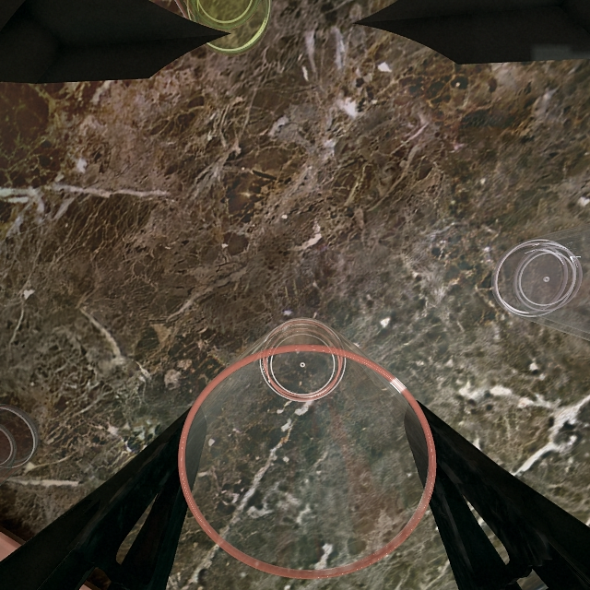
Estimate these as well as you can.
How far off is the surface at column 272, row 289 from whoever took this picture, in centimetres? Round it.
Around 15 cm.
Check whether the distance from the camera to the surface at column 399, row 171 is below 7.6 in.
yep
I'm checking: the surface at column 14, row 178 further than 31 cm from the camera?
nope
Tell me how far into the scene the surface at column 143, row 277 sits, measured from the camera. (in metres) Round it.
I'd say 0.15 m.
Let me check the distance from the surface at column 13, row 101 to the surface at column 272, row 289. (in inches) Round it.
Roughly 8 in.
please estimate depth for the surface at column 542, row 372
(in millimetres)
The camera is 153 mm from the surface at column 542, row 372.
